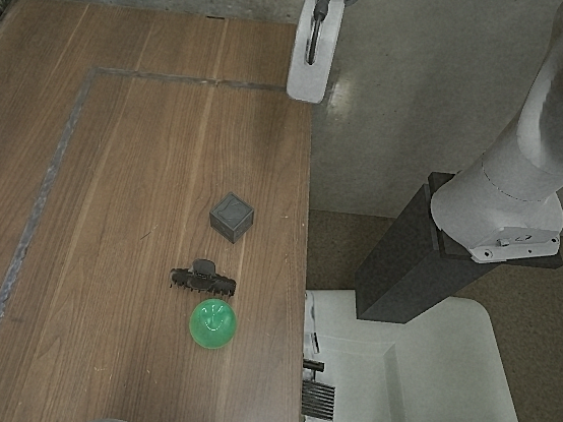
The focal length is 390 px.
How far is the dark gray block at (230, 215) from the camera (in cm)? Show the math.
Physical span ~ 7.1 cm
Edge pixels: (217, 203), (246, 230)
Apparent span = sqrt((246 - 217)**2 + (230 - 203)**2) = 40 px
Depth = focal length * physical span / apparent span = 390 * 7.1 / 40 = 69.2 cm
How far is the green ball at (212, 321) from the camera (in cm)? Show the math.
Physical span ~ 6.9 cm
Edge pixels: (212, 298), (212, 348)
Apparent span = 348 - 298 = 50 px
Depth = focal length * physical span / apparent span = 390 * 6.9 / 50 = 53.8 cm
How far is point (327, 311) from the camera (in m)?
1.137
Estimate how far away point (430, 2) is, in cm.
90.5
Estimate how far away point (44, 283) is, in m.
0.628
